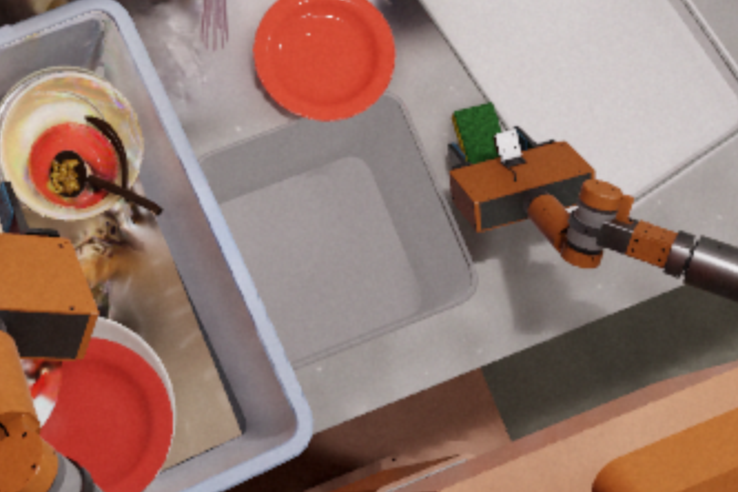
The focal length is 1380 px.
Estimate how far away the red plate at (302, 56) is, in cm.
184.0
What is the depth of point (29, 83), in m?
1.54
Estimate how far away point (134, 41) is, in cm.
152.3
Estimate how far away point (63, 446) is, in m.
1.49
